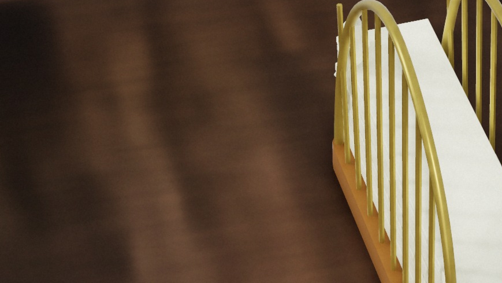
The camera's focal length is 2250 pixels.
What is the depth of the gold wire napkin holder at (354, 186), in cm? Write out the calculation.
True size ≈ 9.3 cm
Edges: (353, 6), (408, 272)
Size in the image = √((408 - 353)² + (272 - 6)²) = 272 px
Depth = focal length · true size / size in the image = 2250 · 9.3 / 272 = 76.9 cm
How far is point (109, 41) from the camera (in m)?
0.906
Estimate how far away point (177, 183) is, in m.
0.845
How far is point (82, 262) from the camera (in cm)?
81.6
